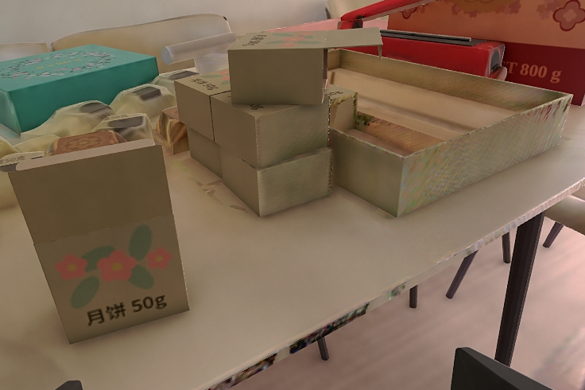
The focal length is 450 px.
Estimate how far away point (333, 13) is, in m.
1.308
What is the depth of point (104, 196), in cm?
27.2
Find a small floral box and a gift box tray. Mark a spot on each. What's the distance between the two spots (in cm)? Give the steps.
Small floral box: at (74, 207), depth ≈ 26.9 cm
Gift box tray: at (480, 125), depth ≈ 57.5 cm
Gap across the image ≈ 41.8 cm
Depth gap = 57.5 − 26.9 = 30.6 cm
Total distance = √(gap across the image² + depth gap²) = √(41.8² + 30.6²) = 51.8 cm
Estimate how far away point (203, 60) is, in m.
0.865
